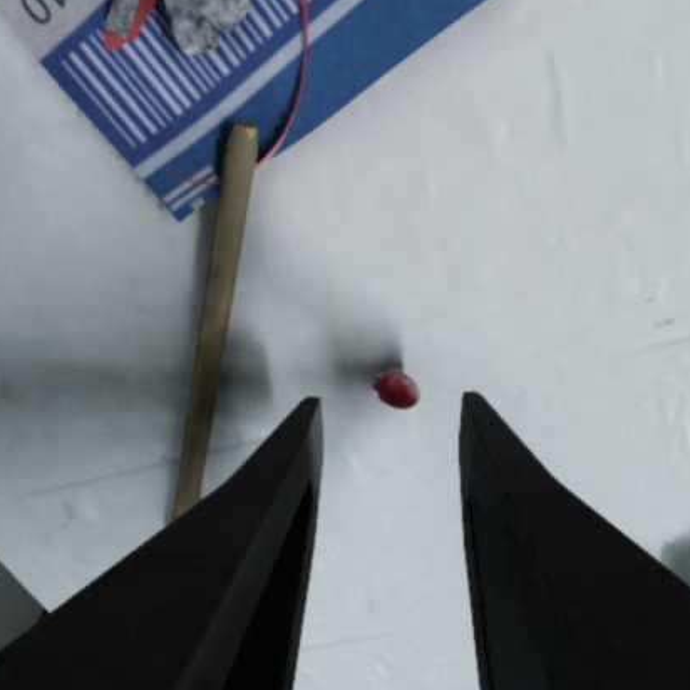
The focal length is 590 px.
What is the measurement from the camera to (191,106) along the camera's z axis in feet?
0.319

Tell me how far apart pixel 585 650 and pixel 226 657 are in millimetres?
34

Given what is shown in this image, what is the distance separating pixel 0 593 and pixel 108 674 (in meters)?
0.517

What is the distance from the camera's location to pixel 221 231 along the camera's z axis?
106mm

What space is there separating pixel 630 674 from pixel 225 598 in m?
0.036

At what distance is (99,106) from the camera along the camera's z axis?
0.321 ft

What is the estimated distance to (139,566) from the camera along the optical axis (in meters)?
0.066

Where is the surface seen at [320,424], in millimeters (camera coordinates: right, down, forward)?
(-4, 14, 116)

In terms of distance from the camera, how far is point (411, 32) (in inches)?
3.26

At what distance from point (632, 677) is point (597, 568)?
13mm

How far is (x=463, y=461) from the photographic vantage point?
110 mm

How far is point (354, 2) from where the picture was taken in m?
0.082

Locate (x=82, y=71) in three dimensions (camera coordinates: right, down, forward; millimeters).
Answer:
(-43, -46, 95)

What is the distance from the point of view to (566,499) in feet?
0.236
